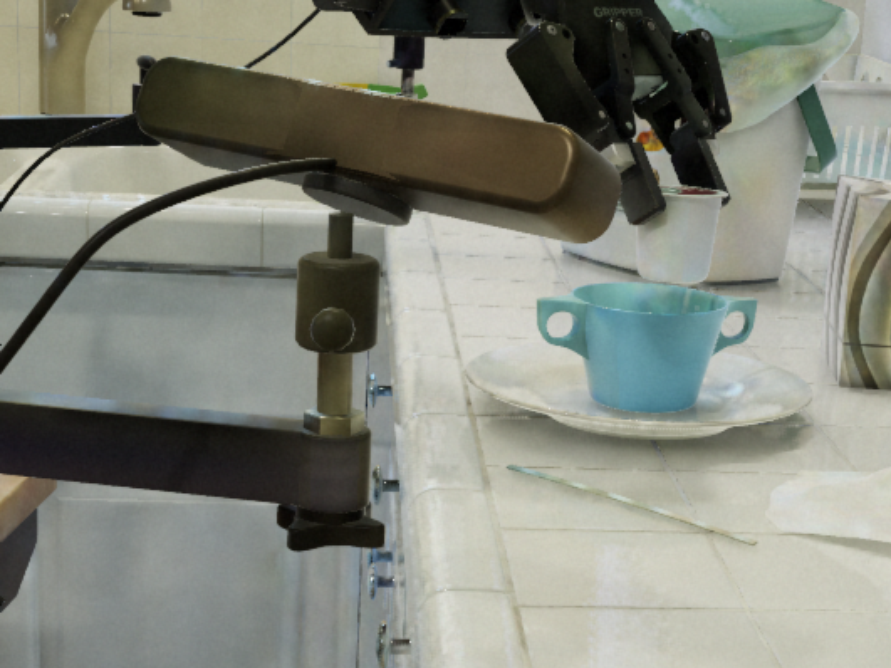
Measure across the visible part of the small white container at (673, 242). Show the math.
Physical size ≈ 5.2 cm
Opposite edges: (664, 281), (688, 186)
Apparent size = √((688 − 664)² + (281 − 186)²) = 98 px
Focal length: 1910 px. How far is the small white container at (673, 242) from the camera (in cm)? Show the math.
Distance from the camera = focal length × physical size ÷ apparent size = 1910 × 5.2 ÷ 98 = 101.3 cm
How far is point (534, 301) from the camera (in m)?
1.52
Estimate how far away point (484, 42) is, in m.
2.48
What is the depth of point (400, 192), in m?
0.60
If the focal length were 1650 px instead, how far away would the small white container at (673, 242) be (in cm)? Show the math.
Distance from the camera = focal length × physical size ÷ apparent size = 1650 × 5.2 ÷ 98 = 87.6 cm
